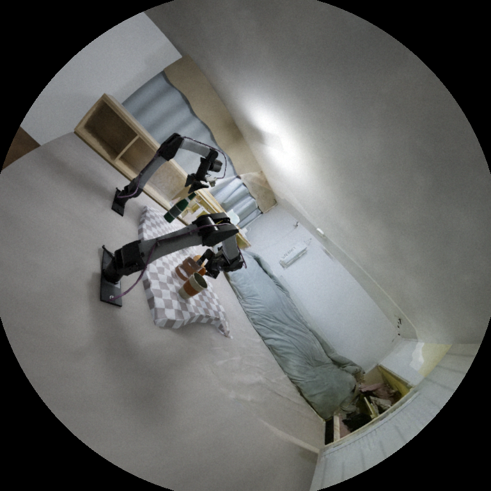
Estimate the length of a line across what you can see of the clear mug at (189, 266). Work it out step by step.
True size ≈ 15.1 cm
Edges: (173, 280), (199, 258)
Size in the image = √((199 - 173)² + (280 - 258)²) = 34 px
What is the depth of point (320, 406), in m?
0.805
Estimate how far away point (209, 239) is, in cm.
53.7
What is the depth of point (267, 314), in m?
1.396
